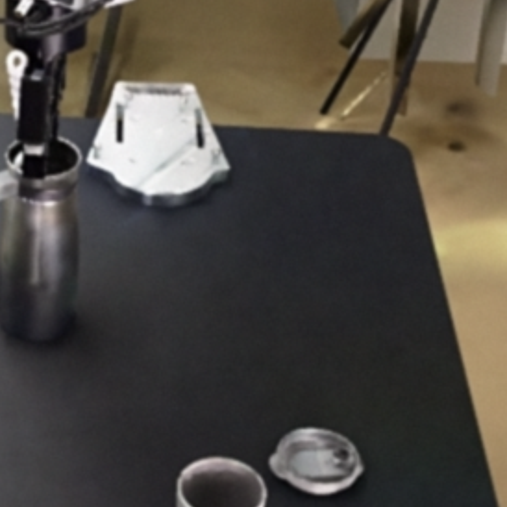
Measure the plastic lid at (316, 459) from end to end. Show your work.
Physical size ≈ 8.9 cm
Edge pixels: (281, 438), (351, 480)
Size in the image = √((351 - 281)² + (480 - 438)²) = 82 px
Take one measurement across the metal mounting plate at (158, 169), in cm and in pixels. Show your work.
Physical size ≈ 17.9 cm
Edge pixels: (92, 142), (219, 146)
Size in the image = √((219 - 92)² + (146 - 142)²) = 127 px
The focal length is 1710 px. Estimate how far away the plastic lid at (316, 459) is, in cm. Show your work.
Distance = focal length · physical size / size in the image = 1710 · 8.9 / 82 = 185.6 cm
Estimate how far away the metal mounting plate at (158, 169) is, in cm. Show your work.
Distance = focal length · physical size / size in the image = 1710 · 17.9 / 127 = 241.0 cm
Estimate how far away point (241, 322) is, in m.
2.030
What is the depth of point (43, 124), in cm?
149.2
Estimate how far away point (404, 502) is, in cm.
179.4
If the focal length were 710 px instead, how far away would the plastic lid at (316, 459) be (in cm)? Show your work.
Distance = focal length · physical size / size in the image = 710 · 8.9 / 82 = 77.1 cm
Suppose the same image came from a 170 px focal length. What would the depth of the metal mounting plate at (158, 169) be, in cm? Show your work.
Distance = focal length · physical size / size in the image = 170 · 17.9 / 127 = 24.0 cm
